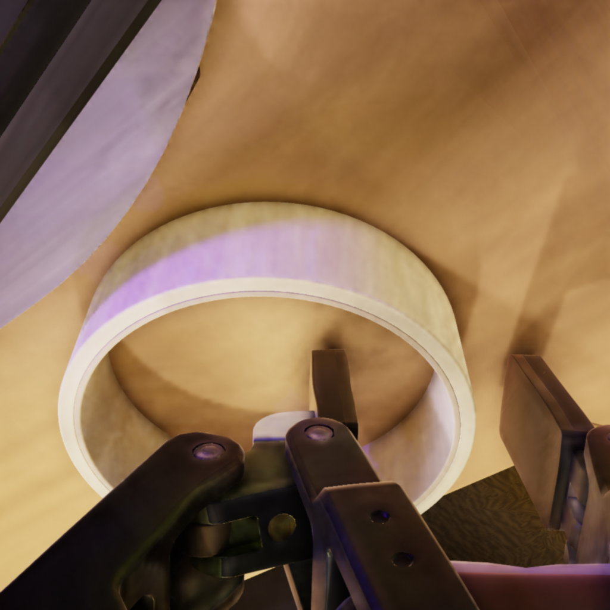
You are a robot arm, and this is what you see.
Please estimate how far the spot at pixel (323,305) lies from the spot at pixel (497,594). In m, please. A rough figure will do. Leave out the unit.
0.08
Does the gap between the lens and the spot at pixel (539,115) exceed 0.2 m? Yes or no?
no
The spot at pixel (201,371) farther than the spot at pixel (259,552) by? In m, please. A rough figure will do. Leave out the unit.
0.05
Give me the depth of the spot at pixel (510,383). In m, please. A rough figure will do. Leave out the unit.
0.16
Tell me how far into the scene the spot at pixel (323,305) sits, measured from the camera. In m, please. A rough figure will do. Leave out the unit.
0.16
Which lies at a shorter distance from the camera: the spot at pixel (246,276) or the spot at pixel (497,594)?
spot at pixel (497,594)
